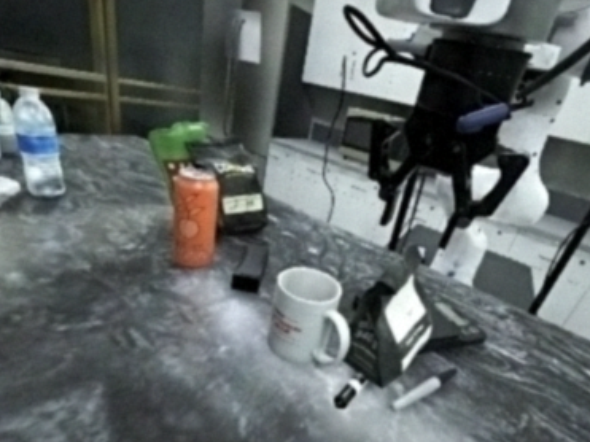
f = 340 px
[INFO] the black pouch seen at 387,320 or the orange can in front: the black pouch
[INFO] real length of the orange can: 0.163 meters
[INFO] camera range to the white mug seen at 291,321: 0.398 meters
